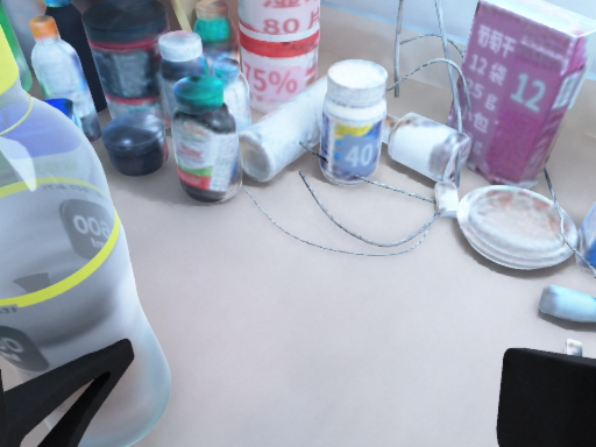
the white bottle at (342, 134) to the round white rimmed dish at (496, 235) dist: 16.4cm
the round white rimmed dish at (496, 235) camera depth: 42.4cm
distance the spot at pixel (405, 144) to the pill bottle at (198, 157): 20.4cm
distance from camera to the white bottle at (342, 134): 44.4cm
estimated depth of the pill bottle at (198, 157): 42.5cm
